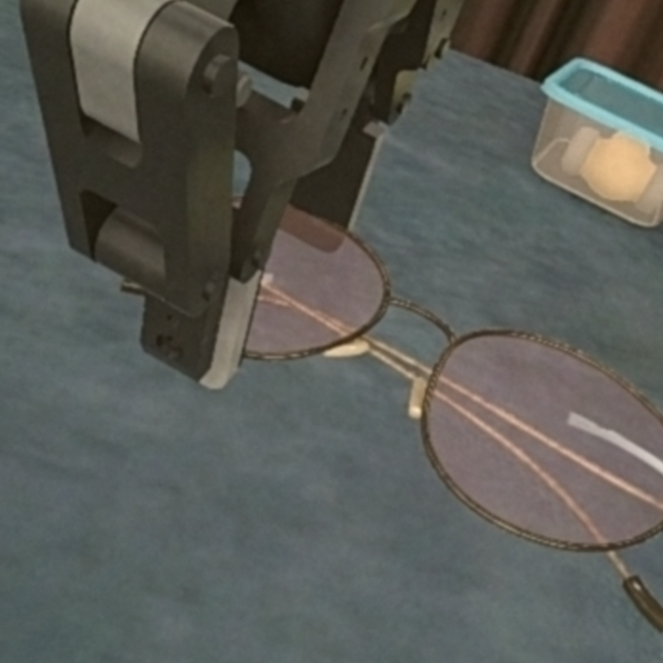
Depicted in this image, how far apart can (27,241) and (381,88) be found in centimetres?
17.7

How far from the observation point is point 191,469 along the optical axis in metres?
0.265

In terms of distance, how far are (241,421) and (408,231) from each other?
20.7 centimetres

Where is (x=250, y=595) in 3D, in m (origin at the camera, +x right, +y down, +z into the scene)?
(-0.020, 0.066, 0.234)

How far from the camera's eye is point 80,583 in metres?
0.218

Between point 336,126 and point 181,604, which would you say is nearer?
point 336,126

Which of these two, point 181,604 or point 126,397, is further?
point 126,397

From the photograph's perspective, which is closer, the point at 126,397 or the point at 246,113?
the point at 246,113

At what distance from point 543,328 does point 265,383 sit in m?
0.169

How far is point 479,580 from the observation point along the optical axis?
27.0 cm

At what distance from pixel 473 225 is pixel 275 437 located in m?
0.256

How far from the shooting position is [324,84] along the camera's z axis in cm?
15.2

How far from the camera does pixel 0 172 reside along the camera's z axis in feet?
1.217

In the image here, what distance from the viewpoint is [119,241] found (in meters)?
0.153

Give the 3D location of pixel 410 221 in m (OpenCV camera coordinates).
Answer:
(0.040, -0.056, 0.484)

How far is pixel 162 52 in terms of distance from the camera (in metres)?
0.110

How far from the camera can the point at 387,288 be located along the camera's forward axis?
0.734 feet
